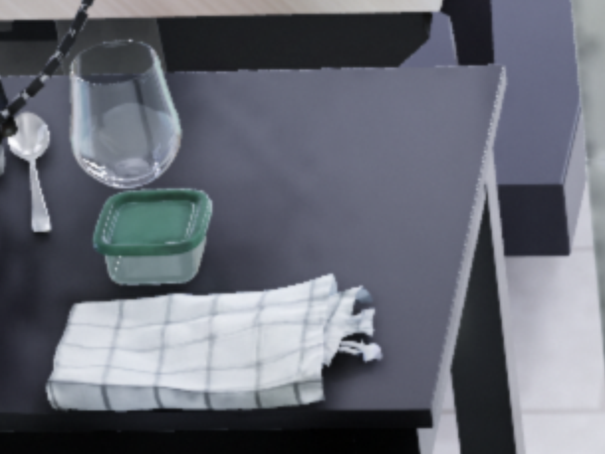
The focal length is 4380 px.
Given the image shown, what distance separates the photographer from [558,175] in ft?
14.93

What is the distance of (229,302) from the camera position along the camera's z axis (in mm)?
3390

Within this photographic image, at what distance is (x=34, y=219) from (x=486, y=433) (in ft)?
1.63

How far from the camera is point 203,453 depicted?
131.80 inches

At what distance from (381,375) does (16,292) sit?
0.33m

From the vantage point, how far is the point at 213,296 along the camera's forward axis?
11.179ft

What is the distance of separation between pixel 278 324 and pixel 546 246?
126.9 cm

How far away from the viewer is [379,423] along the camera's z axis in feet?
10.79

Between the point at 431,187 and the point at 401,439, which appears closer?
the point at 401,439

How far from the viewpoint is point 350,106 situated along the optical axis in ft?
12.01

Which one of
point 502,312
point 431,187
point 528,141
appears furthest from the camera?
point 528,141

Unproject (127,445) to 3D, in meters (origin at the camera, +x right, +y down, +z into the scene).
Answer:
(-0.134, 0.167, 3.354)

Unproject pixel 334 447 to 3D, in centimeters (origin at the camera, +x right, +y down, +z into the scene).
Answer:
(2.4, 16.7, 332.6)

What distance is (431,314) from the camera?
3.38m

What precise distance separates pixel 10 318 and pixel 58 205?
0.16 metres

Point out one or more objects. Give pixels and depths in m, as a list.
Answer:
- white checked cloth (110, 341): 3.379 m
- small green-lidded container (163, 272): 3.452 m
- silver spoon (34, 137): 3.668 m
- glass cup (139, 104): 3.534 m

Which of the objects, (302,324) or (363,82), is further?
(363,82)

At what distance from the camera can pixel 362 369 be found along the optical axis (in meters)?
3.33
